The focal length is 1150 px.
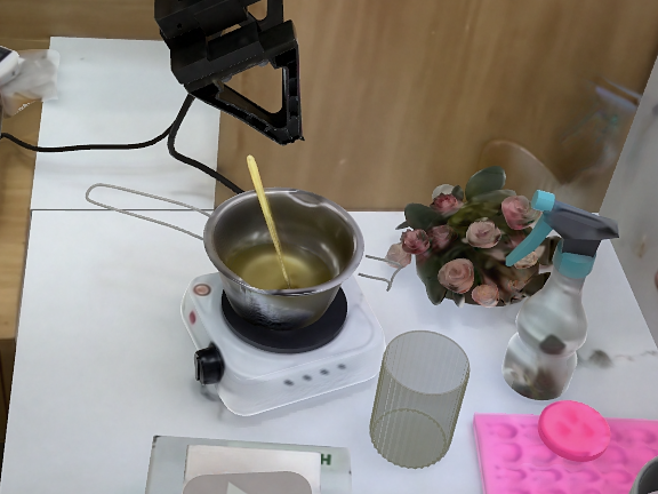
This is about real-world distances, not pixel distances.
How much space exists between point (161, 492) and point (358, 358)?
20.6 centimetres

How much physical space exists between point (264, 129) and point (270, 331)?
0.915 feet

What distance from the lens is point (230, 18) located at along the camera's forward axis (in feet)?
1.893

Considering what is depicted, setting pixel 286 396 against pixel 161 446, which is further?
pixel 286 396

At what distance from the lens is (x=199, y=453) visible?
687 mm

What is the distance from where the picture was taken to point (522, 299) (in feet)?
3.227

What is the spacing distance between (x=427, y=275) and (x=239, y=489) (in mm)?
351

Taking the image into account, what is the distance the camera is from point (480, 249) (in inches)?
38.15

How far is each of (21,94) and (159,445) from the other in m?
0.521

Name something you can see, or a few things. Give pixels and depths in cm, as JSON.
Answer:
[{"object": "ribbed transparent cylinder", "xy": [415, 360], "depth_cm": 86.5}, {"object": "white electric hot plate", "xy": [312, 368], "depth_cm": 86.4}, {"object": "steel melting pot", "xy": [331, 234], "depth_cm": 89.7}]

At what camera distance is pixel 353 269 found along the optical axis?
84.3cm

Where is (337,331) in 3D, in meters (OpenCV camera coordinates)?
(0.007, 0.065, 0.882)

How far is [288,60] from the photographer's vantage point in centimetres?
59.0

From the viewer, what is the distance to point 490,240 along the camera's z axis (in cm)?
95.1

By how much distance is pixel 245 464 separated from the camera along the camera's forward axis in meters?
0.684

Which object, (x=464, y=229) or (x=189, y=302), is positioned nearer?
(x=189, y=302)

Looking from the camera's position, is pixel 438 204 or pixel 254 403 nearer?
pixel 254 403

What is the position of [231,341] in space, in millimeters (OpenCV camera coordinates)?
(-74, 72, 870)
